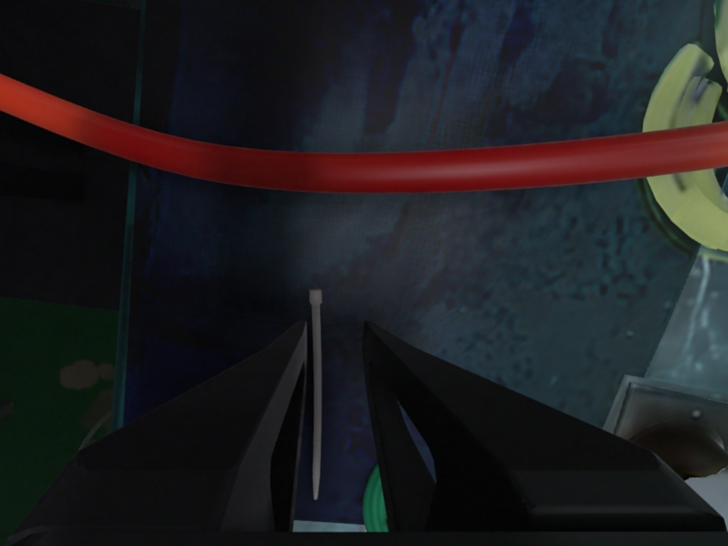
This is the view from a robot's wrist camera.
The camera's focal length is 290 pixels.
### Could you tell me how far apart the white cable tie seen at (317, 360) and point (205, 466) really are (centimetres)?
Around 9.7 centimetres

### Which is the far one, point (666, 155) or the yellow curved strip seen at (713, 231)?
The yellow curved strip seen at (713, 231)

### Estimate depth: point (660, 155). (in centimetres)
Around 7.3 centimetres

